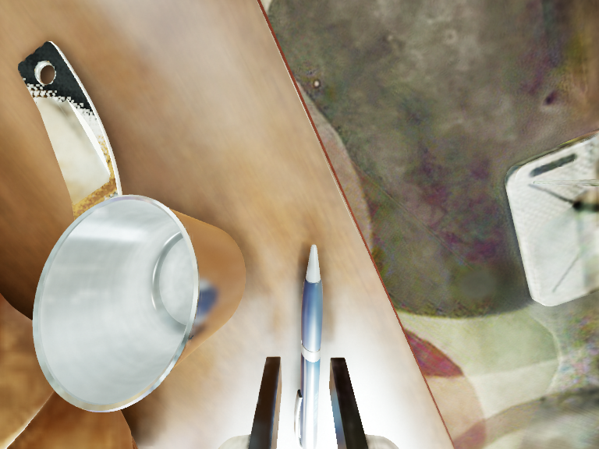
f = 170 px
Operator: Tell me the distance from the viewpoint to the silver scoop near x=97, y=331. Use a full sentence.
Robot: From where the picture was taken, the silver scoop near x=97, y=331 is about 5.7 centimeters away.
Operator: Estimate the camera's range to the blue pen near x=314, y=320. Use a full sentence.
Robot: The blue pen near x=314, y=320 has a depth from the camera of 7.9 centimeters.
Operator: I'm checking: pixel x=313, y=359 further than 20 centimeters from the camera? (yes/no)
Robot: no
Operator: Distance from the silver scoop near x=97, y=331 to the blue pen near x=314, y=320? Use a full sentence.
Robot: The estimated distance from the silver scoop near x=97, y=331 to the blue pen near x=314, y=320 is 7.7 centimeters.
